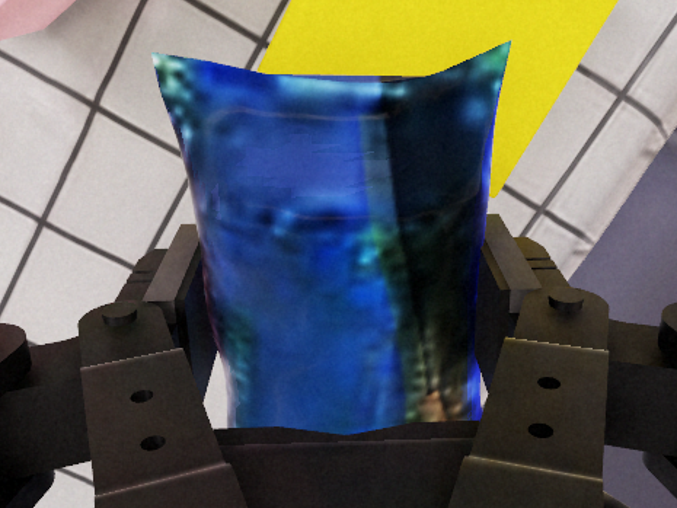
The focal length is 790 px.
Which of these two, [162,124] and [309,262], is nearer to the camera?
[309,262]

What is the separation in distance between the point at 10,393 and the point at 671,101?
0.792 ft

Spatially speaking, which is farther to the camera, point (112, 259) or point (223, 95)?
point (112, 259)

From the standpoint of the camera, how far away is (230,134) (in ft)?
0.411

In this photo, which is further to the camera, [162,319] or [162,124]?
[162,124]

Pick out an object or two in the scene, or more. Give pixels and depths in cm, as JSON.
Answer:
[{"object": "blue packet", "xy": [303, 323], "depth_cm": 13.2}]

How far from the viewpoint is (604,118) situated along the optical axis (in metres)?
0.271

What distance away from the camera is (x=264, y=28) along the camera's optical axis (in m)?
0.260

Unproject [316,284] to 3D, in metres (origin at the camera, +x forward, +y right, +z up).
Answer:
(0.127, -0.003, -0.005)

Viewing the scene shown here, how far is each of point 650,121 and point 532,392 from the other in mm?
216

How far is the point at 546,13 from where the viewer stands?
19.1 cm

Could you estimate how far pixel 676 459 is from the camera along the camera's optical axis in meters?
0.112

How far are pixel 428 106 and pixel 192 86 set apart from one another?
38mm

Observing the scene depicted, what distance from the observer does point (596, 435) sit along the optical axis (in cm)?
7.7

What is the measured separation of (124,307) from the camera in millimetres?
114

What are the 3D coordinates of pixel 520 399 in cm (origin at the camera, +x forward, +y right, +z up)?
(8.4, 1.9, -1.5)

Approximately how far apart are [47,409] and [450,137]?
73 mm

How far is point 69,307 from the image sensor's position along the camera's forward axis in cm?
29.6
